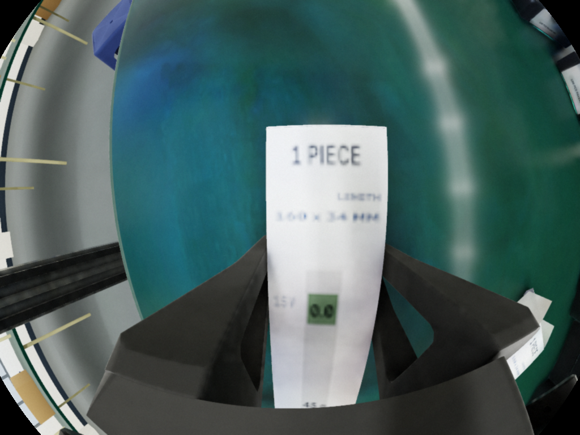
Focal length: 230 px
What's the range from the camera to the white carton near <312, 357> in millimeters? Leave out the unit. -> 84
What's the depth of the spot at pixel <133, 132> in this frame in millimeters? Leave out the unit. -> 159
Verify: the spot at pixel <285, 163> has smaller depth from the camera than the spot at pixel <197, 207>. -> yes
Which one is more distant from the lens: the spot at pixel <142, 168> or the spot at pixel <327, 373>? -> spot at pixel <142, 168>
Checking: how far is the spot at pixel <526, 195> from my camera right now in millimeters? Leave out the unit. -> 111
